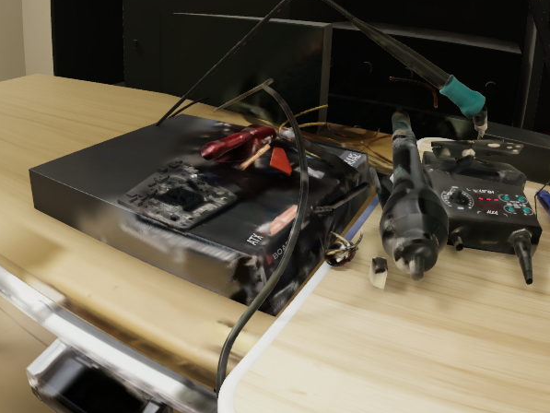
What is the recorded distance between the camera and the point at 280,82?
750 millimetres

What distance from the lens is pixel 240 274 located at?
34.2cm

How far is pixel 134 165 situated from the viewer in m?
0.466

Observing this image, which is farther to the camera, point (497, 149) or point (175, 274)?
point (497, 149)

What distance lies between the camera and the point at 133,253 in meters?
0.397

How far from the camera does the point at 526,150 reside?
1.748 ft

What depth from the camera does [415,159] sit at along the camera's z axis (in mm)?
415

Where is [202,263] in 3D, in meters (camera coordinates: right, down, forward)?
(-0.055, 0.043, 0.357)

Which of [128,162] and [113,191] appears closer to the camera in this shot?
[113,191]

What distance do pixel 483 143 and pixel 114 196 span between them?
0.352 meters

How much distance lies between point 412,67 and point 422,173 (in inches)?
3.64

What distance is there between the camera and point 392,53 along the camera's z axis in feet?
1.295

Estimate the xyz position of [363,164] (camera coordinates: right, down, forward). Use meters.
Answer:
(0.099, -0.046, 0.524)

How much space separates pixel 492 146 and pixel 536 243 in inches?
4.38

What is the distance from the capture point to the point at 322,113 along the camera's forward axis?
0.764 metres

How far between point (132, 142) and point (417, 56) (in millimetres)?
328

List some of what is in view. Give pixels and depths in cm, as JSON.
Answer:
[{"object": "hot air gun", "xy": [411, 212], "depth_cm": 33.5}, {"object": "black soldering station", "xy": [475, 209], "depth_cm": 39.0}]

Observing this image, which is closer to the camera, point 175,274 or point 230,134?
point 175,274
